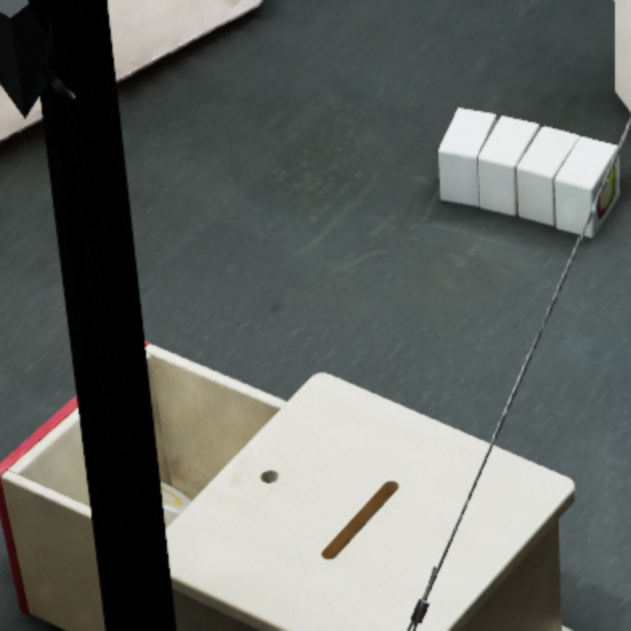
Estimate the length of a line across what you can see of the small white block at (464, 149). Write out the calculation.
Physical span ≈ 4.9 cm
Edges: (454, 202), (472, 110)
Span in the image = √((472 - 454)² + (202 - 110)²) = 94 px
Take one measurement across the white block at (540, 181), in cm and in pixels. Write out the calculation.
Physical span ≈ 5.0 cm
Edges: (530, 219), (555, 128)
Span in the image = √((555 - 530)² + (219 - 128)²) = 94 px
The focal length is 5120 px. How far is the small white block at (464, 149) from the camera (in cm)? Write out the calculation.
Depth = focal length × physical span / span in the image = 5120 × 4.9 / 94 = 266.9 cm
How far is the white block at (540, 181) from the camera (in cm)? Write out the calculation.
Depth = focal length × physical span / span in the image = 5120 × 5.0 / 94 = 272.3 cm
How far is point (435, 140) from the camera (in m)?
2.761
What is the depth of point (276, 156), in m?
2.757
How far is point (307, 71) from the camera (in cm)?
281.0
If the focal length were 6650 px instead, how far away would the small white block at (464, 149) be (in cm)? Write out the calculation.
Depth = focal length × physical span / span in the image = 6650 × 4.9 / 94 = 346.6 cm
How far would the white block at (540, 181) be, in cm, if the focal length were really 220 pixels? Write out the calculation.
Depth = focal length × physical span / span in the image = 220 × 5.0 / 94 = 11.7 cm
